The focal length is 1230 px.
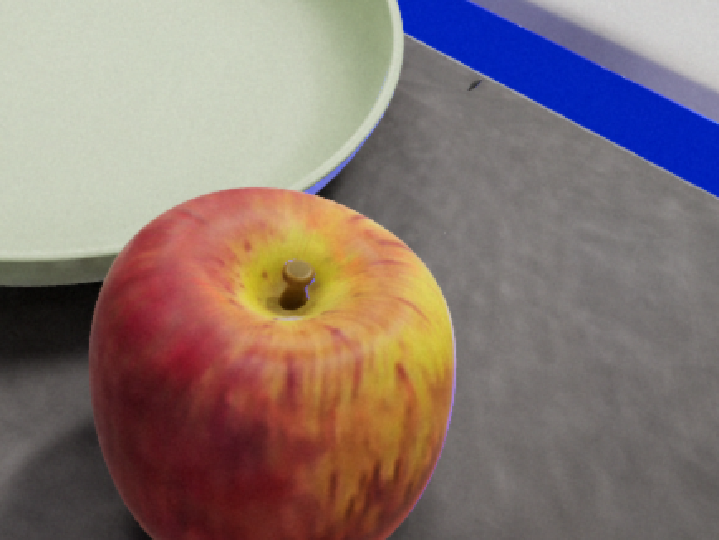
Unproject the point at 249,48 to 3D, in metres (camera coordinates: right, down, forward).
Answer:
(-0.033, -0.065, 0.364)

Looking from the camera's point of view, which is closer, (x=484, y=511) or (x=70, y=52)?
(x=484, y=511)

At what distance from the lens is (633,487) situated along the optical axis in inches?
10.92

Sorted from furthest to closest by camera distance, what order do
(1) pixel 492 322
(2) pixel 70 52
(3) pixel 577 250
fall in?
(2) pixel 70 52, (3) pixel 577 250, (1) pixel 492 322

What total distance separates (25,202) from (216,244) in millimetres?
102

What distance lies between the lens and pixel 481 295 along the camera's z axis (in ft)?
1.023

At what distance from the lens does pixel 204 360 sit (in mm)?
205

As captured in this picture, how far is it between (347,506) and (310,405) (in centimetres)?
2.4

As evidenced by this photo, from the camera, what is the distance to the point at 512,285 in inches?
12.43

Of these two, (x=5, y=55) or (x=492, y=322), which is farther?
(x=5, y=55)

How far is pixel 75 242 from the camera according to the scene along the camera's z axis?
0.300 metres

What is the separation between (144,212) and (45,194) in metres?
0.026

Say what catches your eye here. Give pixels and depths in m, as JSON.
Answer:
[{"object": "red apple", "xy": [337, 368], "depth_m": 0.206}]

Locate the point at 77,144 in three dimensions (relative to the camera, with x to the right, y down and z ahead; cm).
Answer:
(-7.5, -3.3, 32.5)

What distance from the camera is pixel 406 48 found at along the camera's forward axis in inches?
14.96

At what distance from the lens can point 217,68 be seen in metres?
0.355

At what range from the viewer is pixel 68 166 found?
12.55 inches

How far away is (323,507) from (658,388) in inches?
4.51
